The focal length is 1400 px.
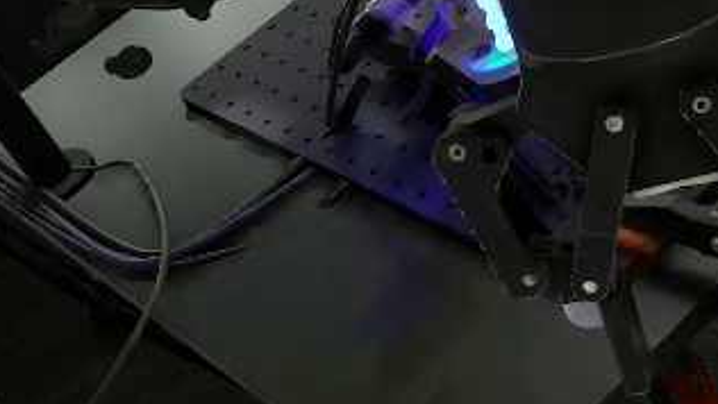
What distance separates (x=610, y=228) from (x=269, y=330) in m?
0.45

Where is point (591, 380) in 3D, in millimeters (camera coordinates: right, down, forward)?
(117, 90, 694)

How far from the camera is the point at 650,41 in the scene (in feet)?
1.20

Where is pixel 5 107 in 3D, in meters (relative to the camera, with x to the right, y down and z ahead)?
(-0.243, -0.065, 1.015)

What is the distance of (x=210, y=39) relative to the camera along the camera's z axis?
1.14 meters

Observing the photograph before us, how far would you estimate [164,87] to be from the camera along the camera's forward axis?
3.655ft

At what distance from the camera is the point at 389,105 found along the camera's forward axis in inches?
36.96

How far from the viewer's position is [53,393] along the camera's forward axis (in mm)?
2262

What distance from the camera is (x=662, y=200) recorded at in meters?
0.70

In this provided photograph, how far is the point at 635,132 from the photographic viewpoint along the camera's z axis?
39.8cm

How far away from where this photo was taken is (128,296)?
0.93 meters

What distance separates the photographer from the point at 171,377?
2.17 meters

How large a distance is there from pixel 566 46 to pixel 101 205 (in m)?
0.69

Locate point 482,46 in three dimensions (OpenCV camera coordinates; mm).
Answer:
(75, -94, 844)
